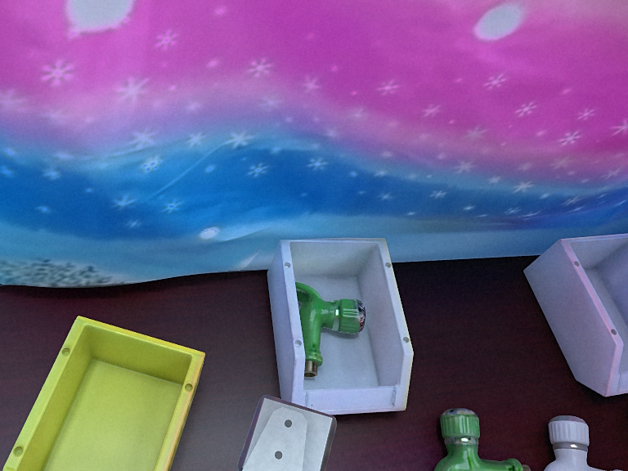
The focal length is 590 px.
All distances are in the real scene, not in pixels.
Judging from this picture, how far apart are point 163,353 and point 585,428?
447mm

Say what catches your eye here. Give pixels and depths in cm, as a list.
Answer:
- white bin (600, 294): 79.4 cm

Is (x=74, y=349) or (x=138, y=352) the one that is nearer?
(x=74, y=349)

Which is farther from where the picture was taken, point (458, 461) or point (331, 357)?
point (331, 357)

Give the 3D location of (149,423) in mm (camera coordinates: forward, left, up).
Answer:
(560, 159, -182)

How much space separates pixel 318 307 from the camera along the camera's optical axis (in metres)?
0.64

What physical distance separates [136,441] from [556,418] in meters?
0.44

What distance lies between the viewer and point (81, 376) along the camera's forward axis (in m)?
0.56

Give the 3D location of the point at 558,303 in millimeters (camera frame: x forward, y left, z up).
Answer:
(731, -296, -83)

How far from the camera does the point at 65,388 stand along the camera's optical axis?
51.3 cm

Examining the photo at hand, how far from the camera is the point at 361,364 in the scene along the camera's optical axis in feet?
2.14

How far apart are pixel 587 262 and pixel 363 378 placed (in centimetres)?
36.4

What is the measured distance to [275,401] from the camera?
33.9 cm

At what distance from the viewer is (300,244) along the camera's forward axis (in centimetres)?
63.2

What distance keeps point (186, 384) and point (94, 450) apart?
0.12 meters

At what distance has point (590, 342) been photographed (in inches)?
27.08

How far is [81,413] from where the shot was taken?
0.55 meters

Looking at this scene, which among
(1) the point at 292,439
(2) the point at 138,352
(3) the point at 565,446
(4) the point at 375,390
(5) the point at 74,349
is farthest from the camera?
(3) the point at 565,446
